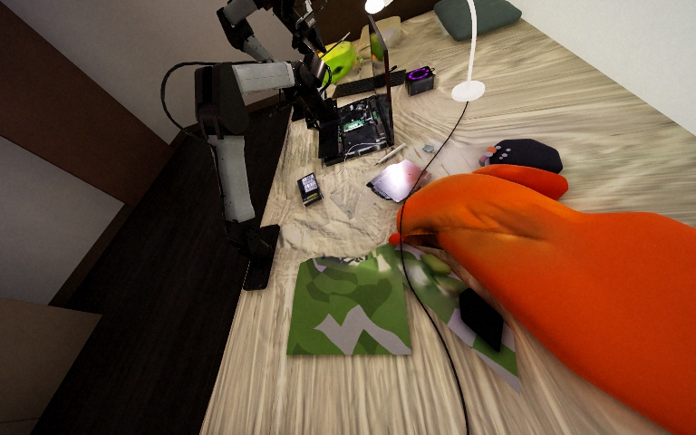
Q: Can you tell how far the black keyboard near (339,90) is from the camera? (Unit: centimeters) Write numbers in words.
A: one hundred seven centimetres
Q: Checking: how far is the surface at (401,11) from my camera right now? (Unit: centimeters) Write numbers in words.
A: one hundred thirty-three centimetres
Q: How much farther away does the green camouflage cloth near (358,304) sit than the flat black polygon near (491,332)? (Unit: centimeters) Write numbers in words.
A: eleven centimetres
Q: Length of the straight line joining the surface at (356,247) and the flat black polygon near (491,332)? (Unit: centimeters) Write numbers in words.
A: thirty-one centimetres
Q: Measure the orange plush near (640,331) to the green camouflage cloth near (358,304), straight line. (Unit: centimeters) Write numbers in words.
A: forty centimetres
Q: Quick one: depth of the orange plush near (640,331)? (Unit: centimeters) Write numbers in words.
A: twenty-seven centimetres
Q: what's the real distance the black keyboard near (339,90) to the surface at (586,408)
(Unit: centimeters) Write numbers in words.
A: one hundred twenty-three centimetres
